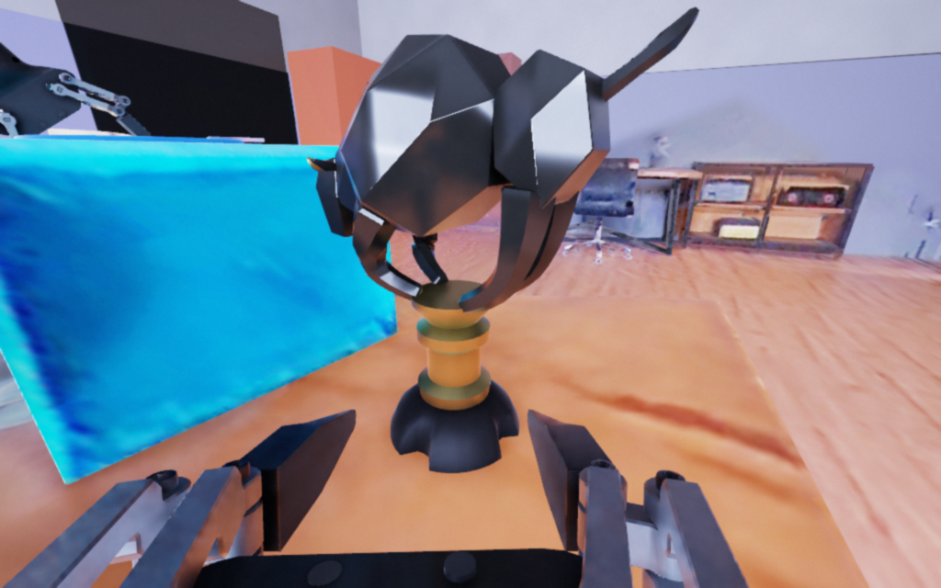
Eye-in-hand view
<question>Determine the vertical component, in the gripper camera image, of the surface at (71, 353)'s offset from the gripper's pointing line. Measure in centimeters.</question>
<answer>1.9 centimetres up</answer>
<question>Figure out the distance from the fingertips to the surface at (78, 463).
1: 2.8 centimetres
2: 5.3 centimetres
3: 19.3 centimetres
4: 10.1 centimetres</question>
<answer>3</answer>
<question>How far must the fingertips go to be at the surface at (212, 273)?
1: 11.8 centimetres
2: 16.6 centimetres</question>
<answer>2</answer>
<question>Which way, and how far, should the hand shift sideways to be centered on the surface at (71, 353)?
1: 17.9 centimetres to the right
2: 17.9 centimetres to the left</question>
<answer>2</answer>
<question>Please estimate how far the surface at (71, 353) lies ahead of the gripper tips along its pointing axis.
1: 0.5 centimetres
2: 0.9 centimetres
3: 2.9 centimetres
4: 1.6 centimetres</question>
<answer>3</answer>
